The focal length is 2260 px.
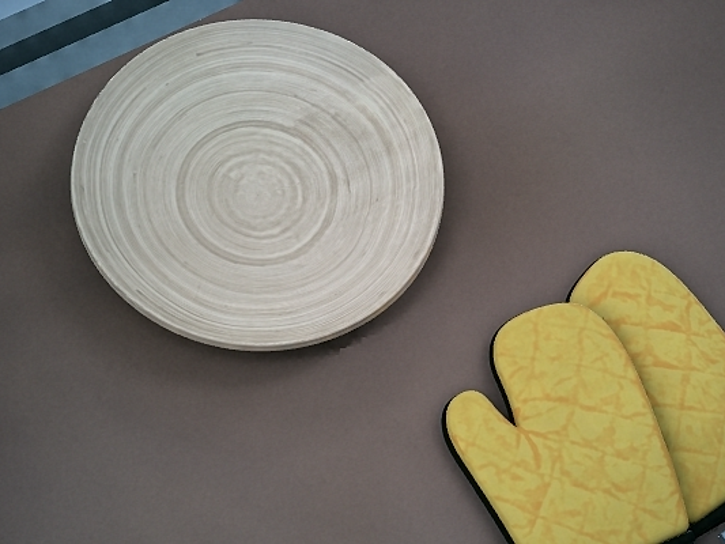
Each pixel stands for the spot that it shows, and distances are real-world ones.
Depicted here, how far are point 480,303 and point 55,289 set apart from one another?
1.112 ft

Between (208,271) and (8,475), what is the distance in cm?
22.4

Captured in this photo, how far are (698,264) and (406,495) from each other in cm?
31.7

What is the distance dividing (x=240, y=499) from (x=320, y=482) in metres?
0.063

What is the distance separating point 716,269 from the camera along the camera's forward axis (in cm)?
183.8

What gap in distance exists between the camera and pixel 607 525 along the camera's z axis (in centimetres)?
170.1

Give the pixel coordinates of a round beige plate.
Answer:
(343, 165)

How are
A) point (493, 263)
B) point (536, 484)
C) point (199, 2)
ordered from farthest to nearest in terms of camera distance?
point (493, 263) > point (536, 484) > point (199, 2)

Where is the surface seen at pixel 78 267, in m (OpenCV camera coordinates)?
(-0.226, -0.004, 1.804)

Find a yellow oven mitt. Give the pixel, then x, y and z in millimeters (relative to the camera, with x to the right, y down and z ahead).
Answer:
(543, 487), at (137, 164, 1715)

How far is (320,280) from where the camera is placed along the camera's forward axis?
1.787 meters

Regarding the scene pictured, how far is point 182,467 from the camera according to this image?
5.682 feet

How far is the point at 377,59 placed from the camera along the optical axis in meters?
1.855

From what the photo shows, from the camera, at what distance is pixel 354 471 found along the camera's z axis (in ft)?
5.705

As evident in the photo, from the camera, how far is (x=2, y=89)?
1.871 ft

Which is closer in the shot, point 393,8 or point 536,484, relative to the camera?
point 536,484

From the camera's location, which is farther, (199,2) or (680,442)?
(680,442)

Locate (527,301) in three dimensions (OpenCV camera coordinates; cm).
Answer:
(13.2, 2.3, 181.5)

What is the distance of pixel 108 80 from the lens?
188.4 cm
